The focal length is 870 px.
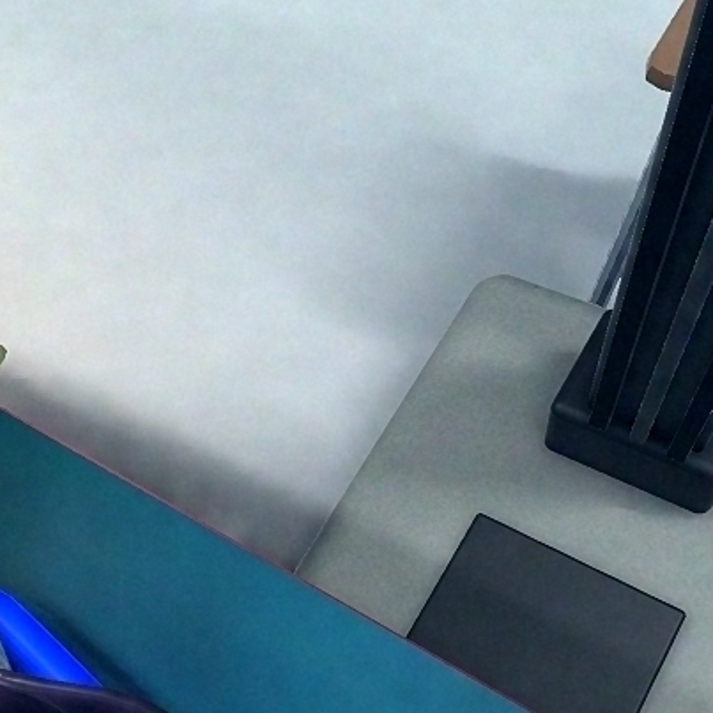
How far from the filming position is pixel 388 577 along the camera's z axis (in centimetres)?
83.9

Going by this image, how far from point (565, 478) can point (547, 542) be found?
0.069 meters

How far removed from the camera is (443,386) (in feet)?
3.099

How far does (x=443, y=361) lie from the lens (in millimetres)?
964

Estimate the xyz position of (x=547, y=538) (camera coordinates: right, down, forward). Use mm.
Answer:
(180, 175, 846)

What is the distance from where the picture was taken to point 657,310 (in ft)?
2.182

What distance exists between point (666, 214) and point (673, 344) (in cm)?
12.8

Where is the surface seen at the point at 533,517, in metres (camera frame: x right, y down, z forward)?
(0.169, 0.157, 0.858)

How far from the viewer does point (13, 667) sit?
25.6cm

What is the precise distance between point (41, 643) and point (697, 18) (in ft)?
1.401

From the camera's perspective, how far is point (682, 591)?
2.654 ft

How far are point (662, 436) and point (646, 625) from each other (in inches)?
6.60

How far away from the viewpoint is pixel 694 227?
585 millimetres

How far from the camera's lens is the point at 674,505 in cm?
85.2

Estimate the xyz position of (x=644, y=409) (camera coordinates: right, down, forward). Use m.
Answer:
(0.232, 0.046, 0.747)

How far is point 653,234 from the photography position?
584 mm

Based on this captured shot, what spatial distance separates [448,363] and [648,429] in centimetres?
24.4
